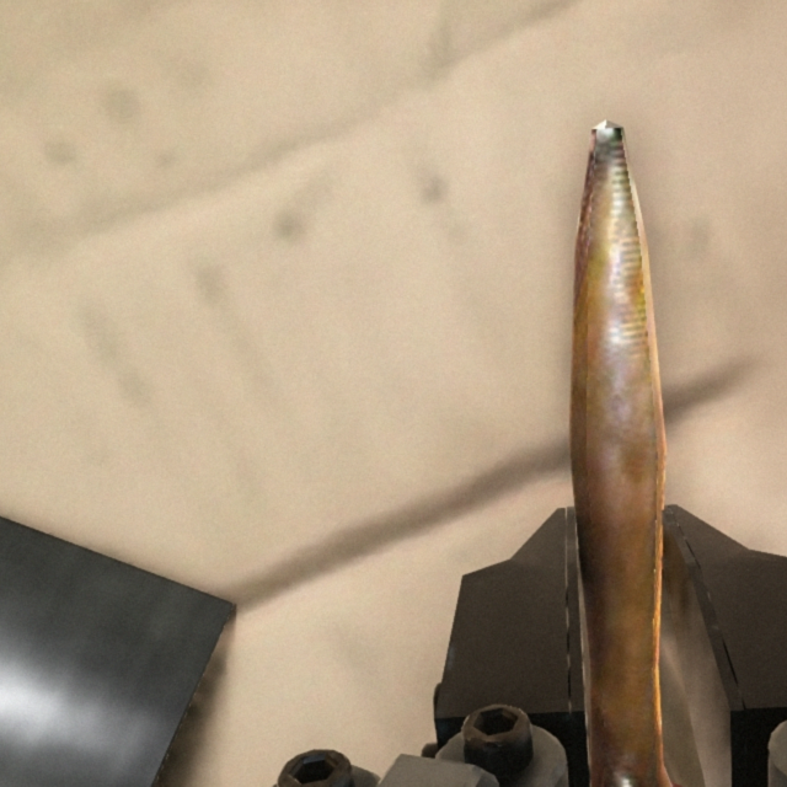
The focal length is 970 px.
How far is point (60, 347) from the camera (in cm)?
14.0
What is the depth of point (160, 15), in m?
0.130
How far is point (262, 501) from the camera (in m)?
0.149
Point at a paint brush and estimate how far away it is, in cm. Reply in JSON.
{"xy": [627, 632], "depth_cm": 13.3}
